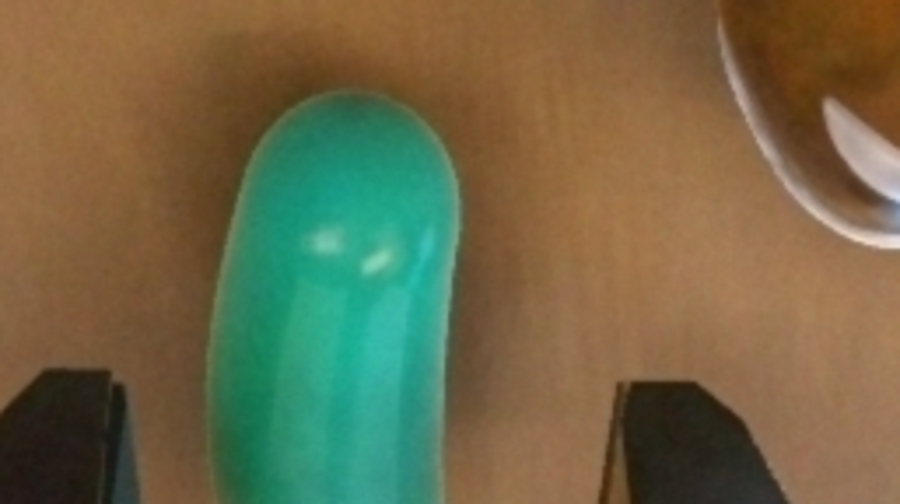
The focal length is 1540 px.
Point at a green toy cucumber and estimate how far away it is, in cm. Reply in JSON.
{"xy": [372, 502], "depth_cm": 14.5}
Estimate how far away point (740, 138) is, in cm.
15.5
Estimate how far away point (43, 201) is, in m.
0.157
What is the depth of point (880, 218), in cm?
12.5
